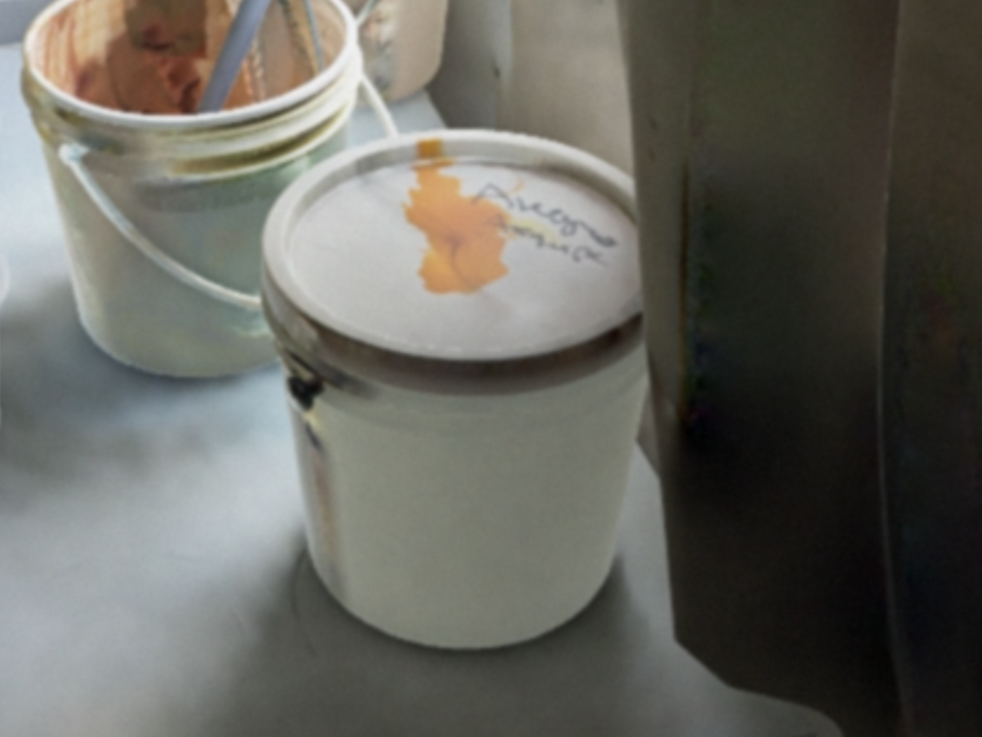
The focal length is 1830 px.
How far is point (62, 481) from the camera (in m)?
1.03
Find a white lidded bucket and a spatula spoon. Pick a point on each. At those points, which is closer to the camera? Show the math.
White lidded bucket: at (406, 559), depth ≈ 88.5 cm
Spatula spoon: at (220, 85), depth ≈ 112.9 cm
Comparison: 88.5 < 112.9
Answer: white lidded bucket
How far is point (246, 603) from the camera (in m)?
0.95
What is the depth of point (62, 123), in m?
1.03
